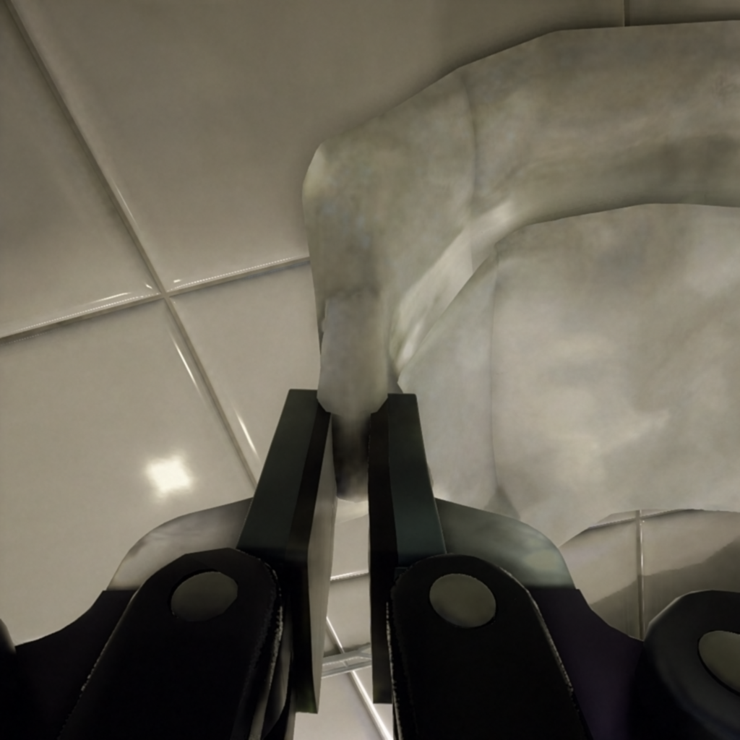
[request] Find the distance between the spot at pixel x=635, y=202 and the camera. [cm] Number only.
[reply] 12
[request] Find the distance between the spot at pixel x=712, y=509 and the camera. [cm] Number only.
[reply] 16
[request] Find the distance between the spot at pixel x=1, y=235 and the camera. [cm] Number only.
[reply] 12
